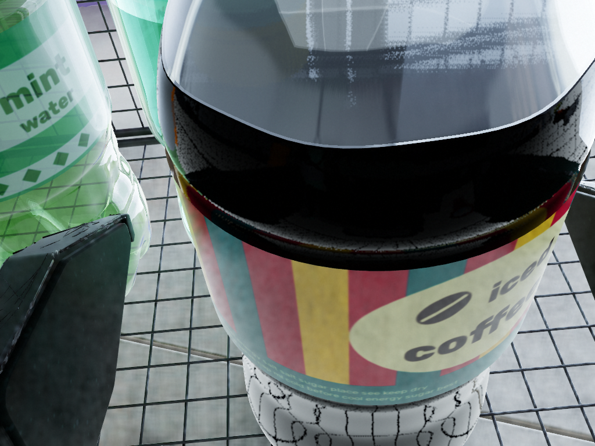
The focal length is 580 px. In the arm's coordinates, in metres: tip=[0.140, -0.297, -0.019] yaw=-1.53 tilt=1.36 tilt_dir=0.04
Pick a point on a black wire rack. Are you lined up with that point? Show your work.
Black wire rack: pixel (140, 141)
Spot straight below the gripper: (345, 393)
Offset right in the picture ≈ -0.078 m
Offset up in the picture ≈ 0.130 m
Picture right, in the arm's axes = (cos(yaw), sin(yaw)) = (cos(-1.53), sin(-1.53)) = (0.041, -0.999)
Picture up, in the arm's axes = (-sin(yaw), cos(yaw)) = (0.999, 0.041)
Move = offset right × picture right + offset up × picture up = -0.078 × (0.041, -0.999) + 0.130 × (0.999, 0.041) = (0.127, 0.083) m
New position = tip + move = (0.140, -0.297) + (0.127, 0.083) = (0.267, -0.214) m
Distance to move = √(0.127² + 0.083²) = 0.152 m
Lined up (within 0.02 m)? 0.152 ≥ 0.02, so no
